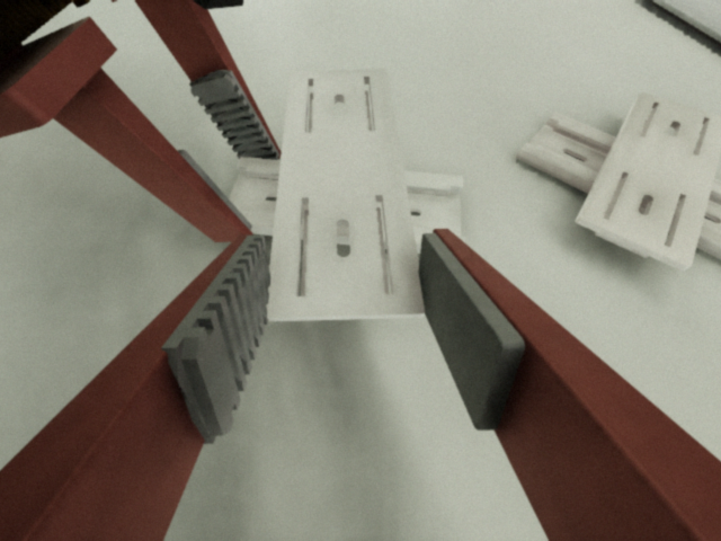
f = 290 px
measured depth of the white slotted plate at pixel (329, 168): 96 mm
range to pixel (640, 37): 232 mm
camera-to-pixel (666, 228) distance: 130 mm
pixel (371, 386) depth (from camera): 110 mm
